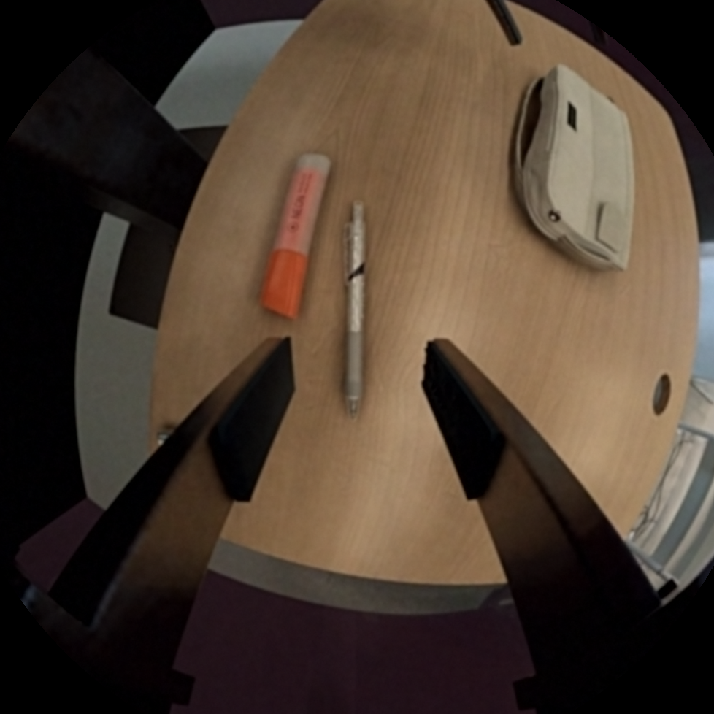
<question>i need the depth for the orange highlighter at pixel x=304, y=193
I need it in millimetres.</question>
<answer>Around 162 mm.</answer>
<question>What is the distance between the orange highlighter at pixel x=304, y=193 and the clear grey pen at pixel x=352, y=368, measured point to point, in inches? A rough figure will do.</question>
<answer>Around 5 in.</answer>
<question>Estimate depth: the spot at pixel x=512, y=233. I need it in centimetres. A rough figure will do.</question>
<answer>Around 18 cm.</answer>
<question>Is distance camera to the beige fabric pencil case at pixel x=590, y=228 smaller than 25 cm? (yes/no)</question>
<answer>Yes.</answer>
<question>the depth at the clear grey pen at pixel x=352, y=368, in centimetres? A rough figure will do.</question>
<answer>Around 18 cm.</answer>
